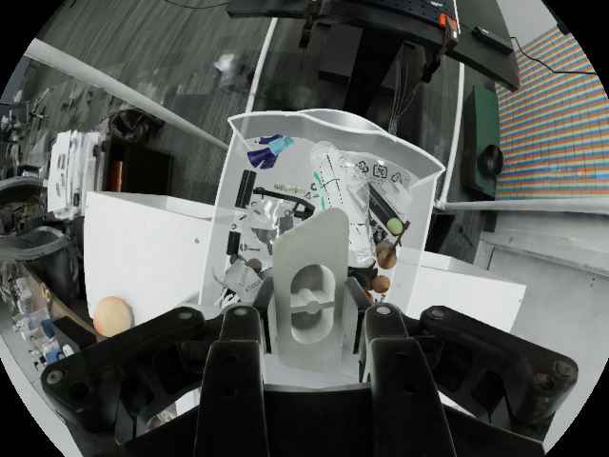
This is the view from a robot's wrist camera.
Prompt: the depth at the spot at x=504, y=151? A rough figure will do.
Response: 0.80 m.

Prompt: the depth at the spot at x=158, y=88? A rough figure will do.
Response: 1.06 m.

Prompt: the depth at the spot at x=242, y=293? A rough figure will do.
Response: 0.16 m.

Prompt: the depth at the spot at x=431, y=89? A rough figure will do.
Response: 0.99 m.

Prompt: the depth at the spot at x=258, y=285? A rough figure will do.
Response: 0.16 m.

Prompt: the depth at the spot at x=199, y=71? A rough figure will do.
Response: 1.05 m.

